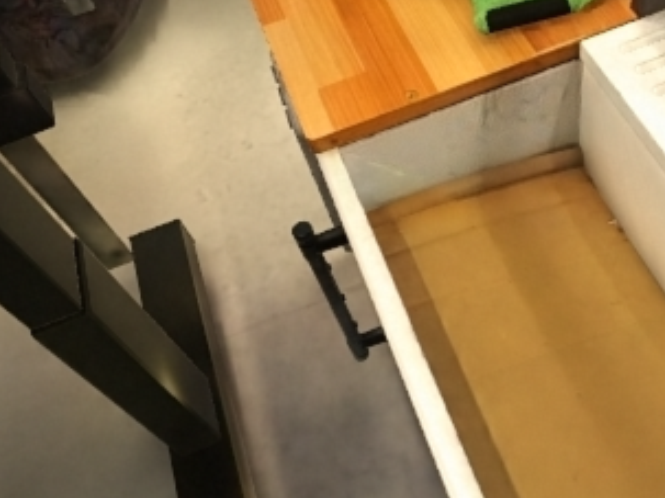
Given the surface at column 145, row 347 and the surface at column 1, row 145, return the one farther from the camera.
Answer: surface at column 145, row 347
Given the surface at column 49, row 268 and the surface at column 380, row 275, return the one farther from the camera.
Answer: surface at column 49, row 268
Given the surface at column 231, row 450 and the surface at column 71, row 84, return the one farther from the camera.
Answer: surface at column 71, row 84
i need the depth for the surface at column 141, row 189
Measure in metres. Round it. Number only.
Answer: 1.24
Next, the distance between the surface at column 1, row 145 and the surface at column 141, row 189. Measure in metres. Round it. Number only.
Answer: 0.87
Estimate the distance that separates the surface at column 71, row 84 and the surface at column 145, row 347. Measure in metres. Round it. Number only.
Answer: 0.82
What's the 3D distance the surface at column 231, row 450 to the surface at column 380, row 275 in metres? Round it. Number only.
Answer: 0.58
